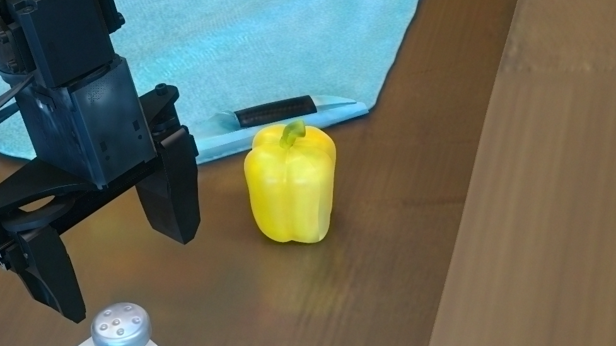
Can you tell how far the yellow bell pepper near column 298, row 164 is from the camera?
708 mm

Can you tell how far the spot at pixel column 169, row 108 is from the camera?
579 mm

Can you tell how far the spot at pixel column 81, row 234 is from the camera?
759 mm

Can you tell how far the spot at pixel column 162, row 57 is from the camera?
867 mm

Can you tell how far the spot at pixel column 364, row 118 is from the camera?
818 mm

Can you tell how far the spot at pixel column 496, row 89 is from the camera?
619 mm

